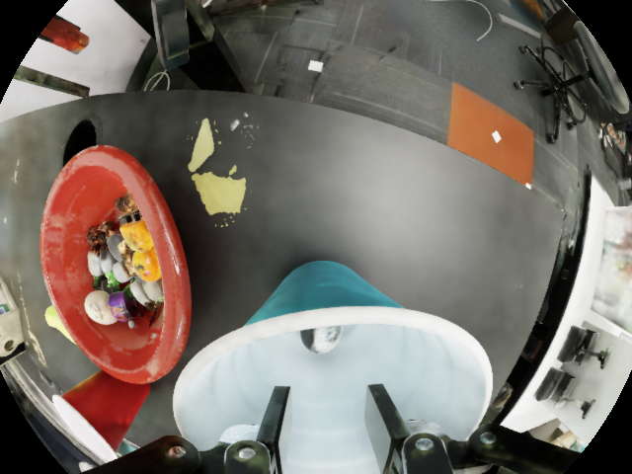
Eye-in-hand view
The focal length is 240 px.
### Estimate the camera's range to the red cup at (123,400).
123 millimetres

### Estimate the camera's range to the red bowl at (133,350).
131 millimetres

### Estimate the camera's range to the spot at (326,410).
101 millimetres

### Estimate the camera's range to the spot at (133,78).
720 millimetres

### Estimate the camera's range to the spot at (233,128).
147 millimetres

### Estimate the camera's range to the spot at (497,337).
172 millimetres

